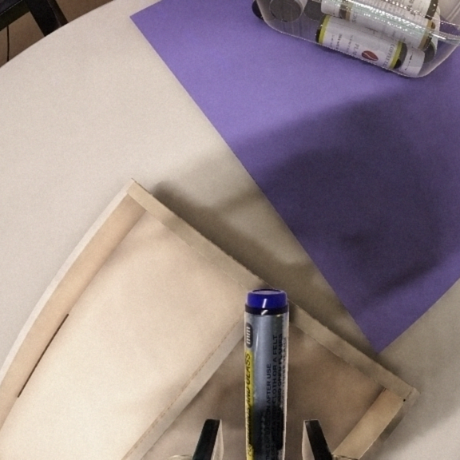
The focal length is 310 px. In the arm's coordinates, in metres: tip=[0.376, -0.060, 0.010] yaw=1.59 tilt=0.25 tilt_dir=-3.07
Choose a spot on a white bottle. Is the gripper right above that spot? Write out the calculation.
White bottle: pixel (362, 50)
Going straight down, the gripper lands at: (262, 430)
Error right in the image: about 0.068 m
Error up in the image: about 0.227 m
Image right, in the arm's axes = (cos(yaw), sin(yaw)) = (cos(1.59), sin(1.59)) = (-0.019, 1.000)
Image up, in the arm's axes = (-sin(yaw), cos(yaw)) = (-1.000, -0.019)
Move = error right * image right + error up * image up = 0.068 * (-0.019, 1.000) + 0.227 * (-1.000, -0.019) = (-0.228, 0.064) m
Goal = tip + move = (0.376, -0.060) + (-0.228, 0.064) = (0.148, 0.004) m
Distance to move = sqrt((-0.228)^2 + 0.064^2) = 0.237 m
Lined up (within 0.02 m)? 0.237 >= 0.02, so no
